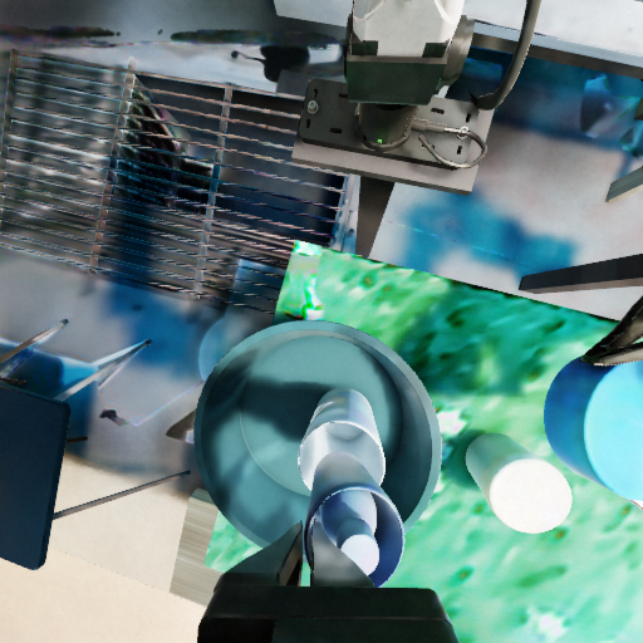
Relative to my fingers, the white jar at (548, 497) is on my right.
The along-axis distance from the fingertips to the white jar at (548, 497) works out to 10.7 cm.
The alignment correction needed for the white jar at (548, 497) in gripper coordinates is 22.8 cm right and 3.7 cm down.
